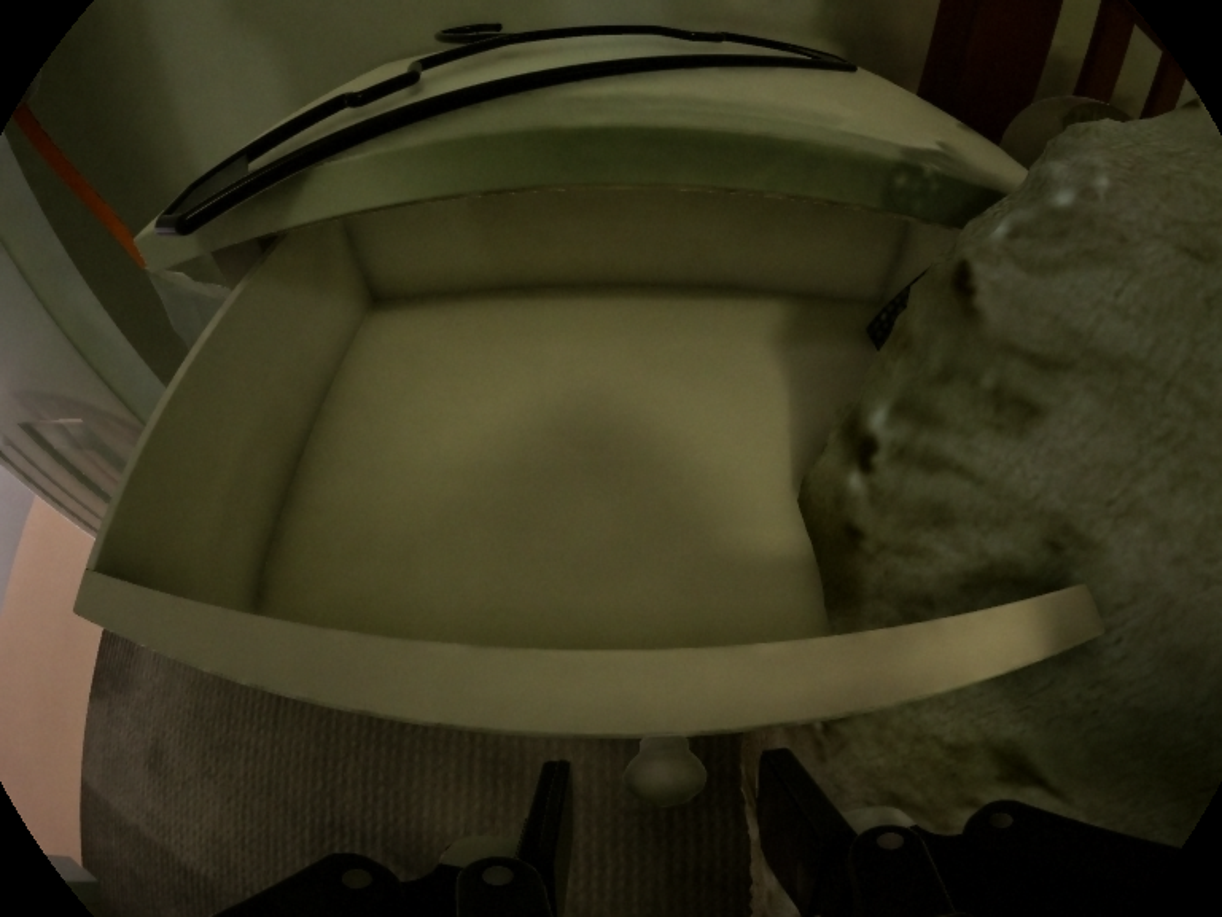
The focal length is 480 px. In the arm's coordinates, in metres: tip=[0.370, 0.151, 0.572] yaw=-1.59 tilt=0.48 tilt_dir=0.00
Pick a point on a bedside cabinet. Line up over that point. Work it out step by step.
Bedside cabinet: pixel (519, 538)
Going straight down, the gripper lands at: (624, 750)
Error right in the picture ≈ -0.043 m
Error up in the picture ≈ 0.075 m
Picture right, in the arm's axes = (cos(yaw), sin(yaw)) = (cos(-1.59), sin(-1.59)) = (-0.019, -1.000)
Picture up, in the arm's axes = (-sin(yaw), cos(yaw)) = (1.000, -0.019)
Move = error right × picture right + error up × picture up = -0.043 × (-0.019, -1.000) + 0.075 × (1.000, -0.019) = (0.076, 0.042) m
Goal = tip + move = (0.370, 0.151) + (0.076, 0.042) = (0.446, 0.193) m
Distance to move = √(0.076² + 0.042²) = 0.087 m
Lined up to begin with (within 0.02 m)? 0.087 ≥ 0.02, so no
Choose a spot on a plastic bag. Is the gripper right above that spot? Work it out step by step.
Plastic bag: pixel (177, 290)
Going straight down, the gripper lands at: (624, 750)
Error right in the picture ≈ -0.352 m
Error up in the picture ≈ 0.256 m
Picture right, in the arm's axes = (cos(yaw), sin(yaw)) = (cos(-1.59), sin(-1.59)) = (-0.019, -1.000)
Picture up, in the arm's axes = (-sin(yaw), cos(yaw)) = (1.000, -0.019)
Move = error right × picture right + error up × picture up = -0.352 × (-0.019, -1.000) + 0.256 × (1.000, -0.019) = (0.263, 0.347) m
Goal = tip + move = (0.370, 0.151) + (0.263, 0.347) = (0.633, 0.498) m
Distance to move = √(0.263² + 0.347²) = 0.435 m
Lined up (within 0.02 m)? 0.435 ≥ 0.02, so no
